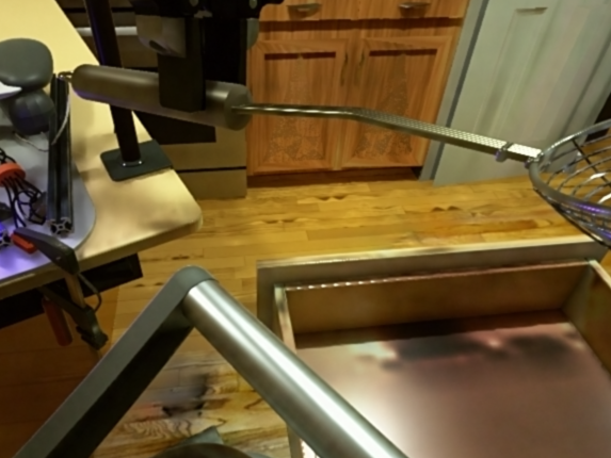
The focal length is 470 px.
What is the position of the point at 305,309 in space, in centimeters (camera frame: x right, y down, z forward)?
(-0.2, 10.3, 59.6)

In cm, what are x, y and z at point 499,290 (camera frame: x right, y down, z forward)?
(25.7, 8.2, 64.1)

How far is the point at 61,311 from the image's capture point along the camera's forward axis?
1.916 feet

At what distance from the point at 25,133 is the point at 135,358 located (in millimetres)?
613

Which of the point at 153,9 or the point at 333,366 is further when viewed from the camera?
the point at 333,366

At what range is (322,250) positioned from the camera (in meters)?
1.787

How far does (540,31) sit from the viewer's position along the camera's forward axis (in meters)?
1.755

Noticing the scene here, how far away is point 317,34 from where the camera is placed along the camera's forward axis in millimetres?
1636

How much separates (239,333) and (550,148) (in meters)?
0.121

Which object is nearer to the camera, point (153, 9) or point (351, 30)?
point (153, 9)

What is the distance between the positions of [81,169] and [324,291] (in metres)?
0.376

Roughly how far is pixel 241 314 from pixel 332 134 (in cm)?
177.9

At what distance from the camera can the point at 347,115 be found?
0.172 m

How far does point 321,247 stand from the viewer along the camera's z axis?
180.0 centimetres

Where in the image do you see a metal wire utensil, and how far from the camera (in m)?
(138, 90), 0.225 m

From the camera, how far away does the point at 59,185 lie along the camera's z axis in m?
0.566

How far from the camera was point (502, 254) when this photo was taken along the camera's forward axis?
24.10 inches

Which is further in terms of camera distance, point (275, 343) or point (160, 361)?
point (160, 361)
